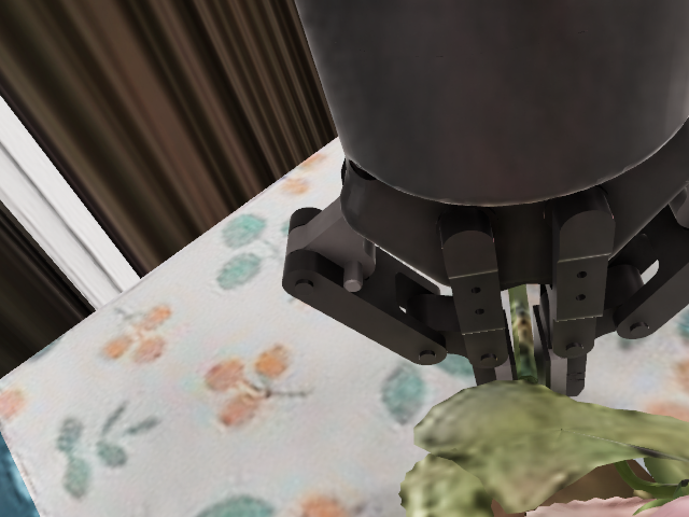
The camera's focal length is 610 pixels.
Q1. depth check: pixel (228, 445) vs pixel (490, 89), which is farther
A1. pixel (228, 445)

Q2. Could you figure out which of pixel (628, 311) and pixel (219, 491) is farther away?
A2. pixel (219, 491)

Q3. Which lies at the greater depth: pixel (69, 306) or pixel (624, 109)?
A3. pixel (69, 306)

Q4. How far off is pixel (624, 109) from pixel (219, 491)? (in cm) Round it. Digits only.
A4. 25

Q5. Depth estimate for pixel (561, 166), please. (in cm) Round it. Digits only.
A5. 10

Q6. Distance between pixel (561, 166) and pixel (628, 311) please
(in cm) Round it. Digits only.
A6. 9

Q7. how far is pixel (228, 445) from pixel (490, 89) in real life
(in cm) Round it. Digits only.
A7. 25

